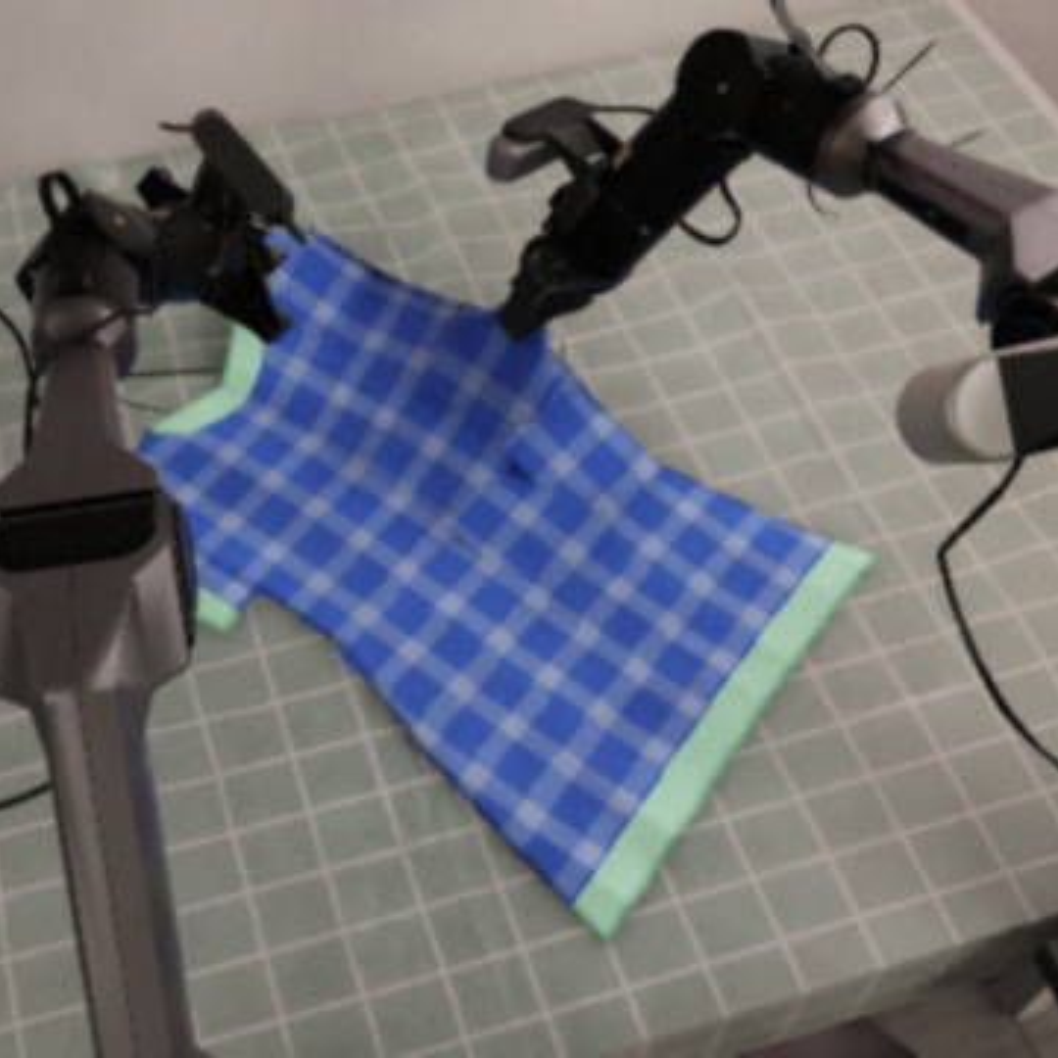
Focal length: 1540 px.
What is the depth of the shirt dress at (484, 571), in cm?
108.3
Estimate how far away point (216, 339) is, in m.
1.159
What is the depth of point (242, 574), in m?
1.027
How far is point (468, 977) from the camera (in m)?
0.868
